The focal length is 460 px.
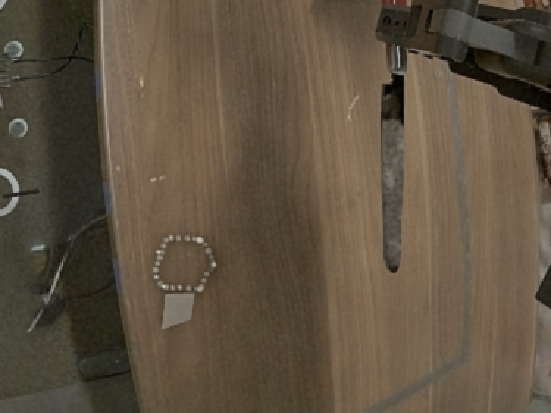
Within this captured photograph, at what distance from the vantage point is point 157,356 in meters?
0.390

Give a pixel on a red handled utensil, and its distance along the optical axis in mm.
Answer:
[390,177], 248 mm

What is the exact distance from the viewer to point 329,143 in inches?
19.33

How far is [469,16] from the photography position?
0.463 ft

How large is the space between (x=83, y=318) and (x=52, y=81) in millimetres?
643

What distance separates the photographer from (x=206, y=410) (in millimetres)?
416

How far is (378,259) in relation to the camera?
0.533 meters

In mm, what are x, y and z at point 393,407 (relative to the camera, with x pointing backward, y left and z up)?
(-559, -155, -266)

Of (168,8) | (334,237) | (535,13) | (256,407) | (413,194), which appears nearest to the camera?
(535,13)

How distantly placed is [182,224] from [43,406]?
0.921 metres

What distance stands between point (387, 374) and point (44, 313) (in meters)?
0.915

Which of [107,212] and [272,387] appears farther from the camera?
[272,387]

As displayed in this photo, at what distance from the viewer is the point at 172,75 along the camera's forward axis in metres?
0.394

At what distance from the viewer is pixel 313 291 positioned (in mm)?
482

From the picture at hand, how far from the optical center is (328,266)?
492 millimetres

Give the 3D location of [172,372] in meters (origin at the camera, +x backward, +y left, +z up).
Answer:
(-0.398, 0.094, -0.152)

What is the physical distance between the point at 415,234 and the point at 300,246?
180 millimetres
